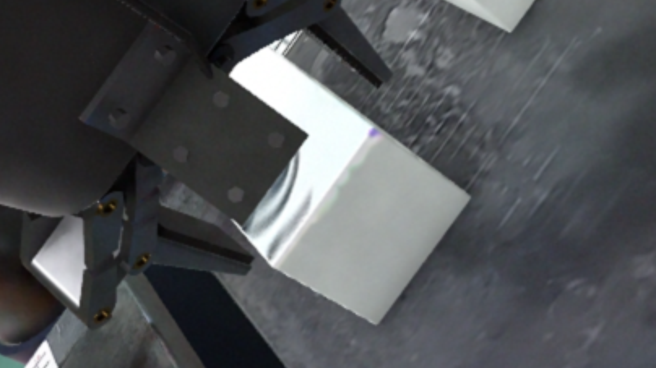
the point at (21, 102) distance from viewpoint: 234 millimetres
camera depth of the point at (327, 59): 581 millimetres
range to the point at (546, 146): 436 millimetres
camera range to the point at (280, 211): 436 millimetres
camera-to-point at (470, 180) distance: 459 millimetres
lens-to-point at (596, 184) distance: 409 millimetres
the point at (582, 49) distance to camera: 447 millimetres
